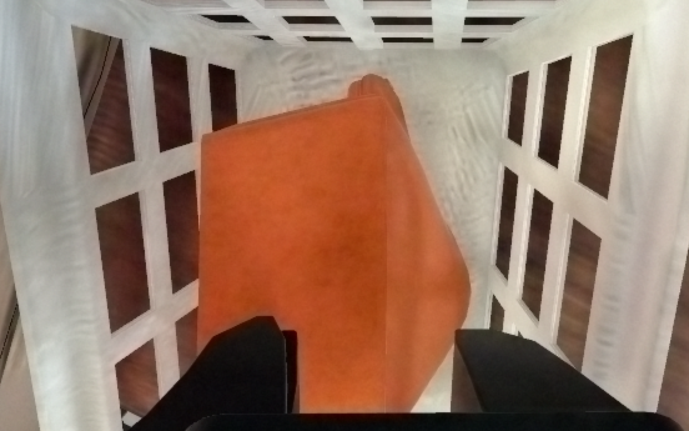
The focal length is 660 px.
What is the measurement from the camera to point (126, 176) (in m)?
0.12

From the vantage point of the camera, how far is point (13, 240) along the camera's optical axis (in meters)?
0.10

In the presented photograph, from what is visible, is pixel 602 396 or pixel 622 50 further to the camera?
pixel 622 50

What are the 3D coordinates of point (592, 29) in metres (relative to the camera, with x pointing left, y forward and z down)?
(-0.038, 0.104, -0.029)

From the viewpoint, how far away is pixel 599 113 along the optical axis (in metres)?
0.15

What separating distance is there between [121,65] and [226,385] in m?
0.11

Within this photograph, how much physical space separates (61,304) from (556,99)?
0.357ft

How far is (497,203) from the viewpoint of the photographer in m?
0.15

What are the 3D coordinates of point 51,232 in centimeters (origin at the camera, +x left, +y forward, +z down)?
(4.9, 11.1, 0.3)

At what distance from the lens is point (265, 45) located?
15.0 centimetres

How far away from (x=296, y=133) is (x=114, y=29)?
40mm

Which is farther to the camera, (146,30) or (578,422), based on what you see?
(146,30)

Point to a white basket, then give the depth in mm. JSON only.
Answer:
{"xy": [40, 155], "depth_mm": 107}

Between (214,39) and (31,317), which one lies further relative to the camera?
(214,39)

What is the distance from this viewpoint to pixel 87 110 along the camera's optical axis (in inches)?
6.81

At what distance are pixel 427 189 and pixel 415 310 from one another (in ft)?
0.08

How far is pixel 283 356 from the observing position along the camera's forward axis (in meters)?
0.09

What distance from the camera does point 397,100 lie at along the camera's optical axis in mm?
148
